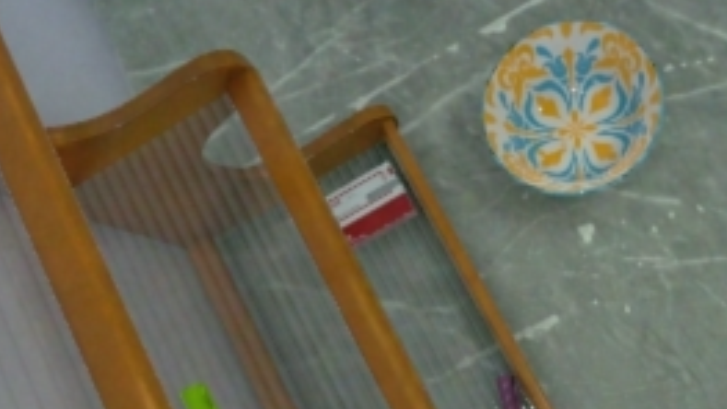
[request] How far away from the viewer does the brown wooden rack at x=134, y=241 sit?
a) 163 cm
b) 44 cm
c) 85 cm
[reply] b)
[request] Tell me the depth offset from the point at x=277, y=125 to the point at x=720, y=103.
a) 7 cm
b) 3 cm
[reply] a)
[request] Depth-wise, the point at x=100, y=17 or the point at x=512, y=183: which comes first?
a) the point at x=100, y=17
b) the point at x=512, y=183
[reply] b)
[request] Give me the depth of the point at x=463, y=214.
a) 54 cm
b) 28 cm
[reply] a)
